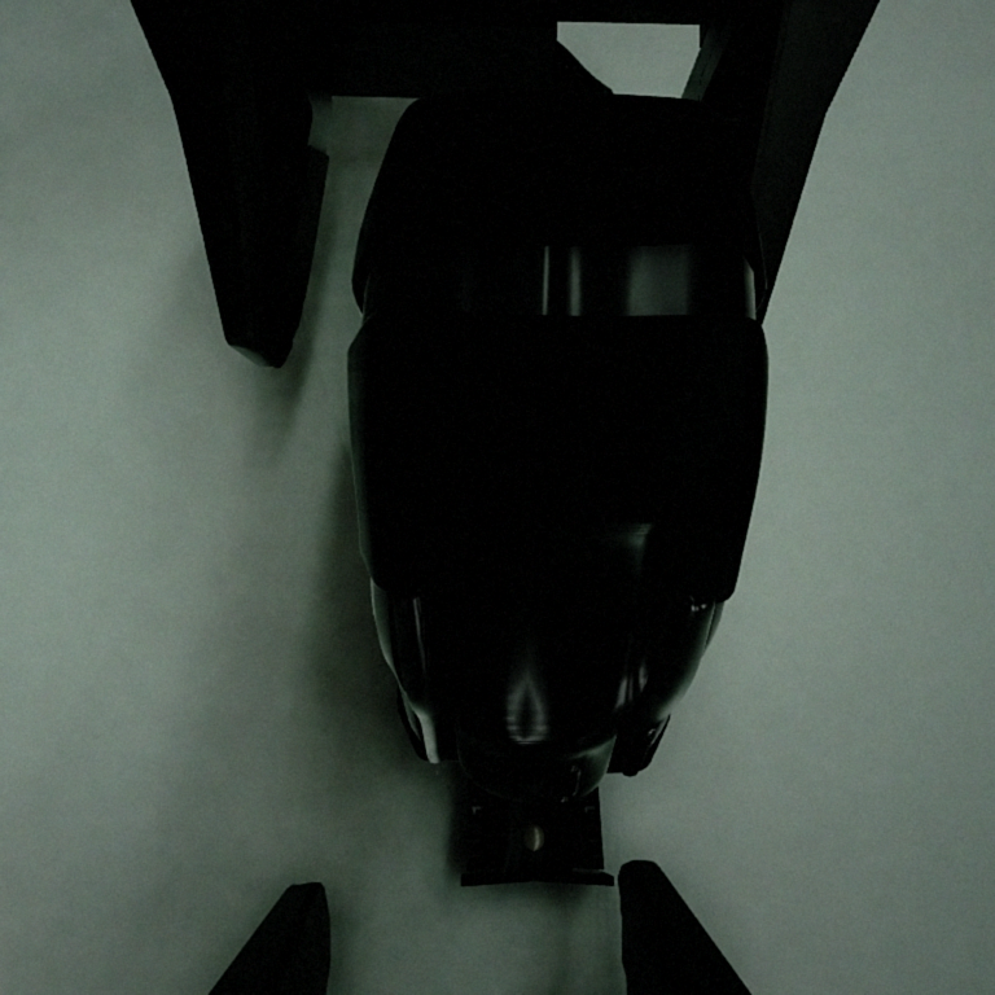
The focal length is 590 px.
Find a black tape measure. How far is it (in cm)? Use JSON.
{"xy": [596, 358], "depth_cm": 5.2}
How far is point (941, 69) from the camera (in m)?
0.200
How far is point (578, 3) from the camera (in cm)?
12.0
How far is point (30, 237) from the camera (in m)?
0.169
